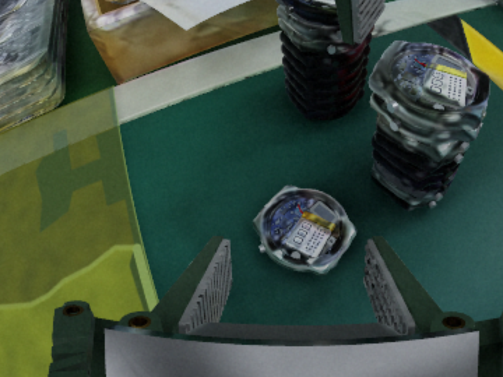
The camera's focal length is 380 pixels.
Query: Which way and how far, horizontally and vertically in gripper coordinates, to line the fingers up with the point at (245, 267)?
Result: Left by 2.6 centimeters, down by 1.2 centimeters.
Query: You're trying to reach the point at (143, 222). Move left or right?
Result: Left.
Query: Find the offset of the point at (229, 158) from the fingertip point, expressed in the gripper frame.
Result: Left by 4.0 centimeters, up by 3.5 centimeters, forward by 6.6 centimeters.
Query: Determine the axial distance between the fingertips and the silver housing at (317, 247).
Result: 1.6 centimeters.
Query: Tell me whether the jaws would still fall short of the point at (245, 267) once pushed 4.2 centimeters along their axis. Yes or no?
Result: No.
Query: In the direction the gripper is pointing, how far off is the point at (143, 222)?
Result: 3.4 centimeters.
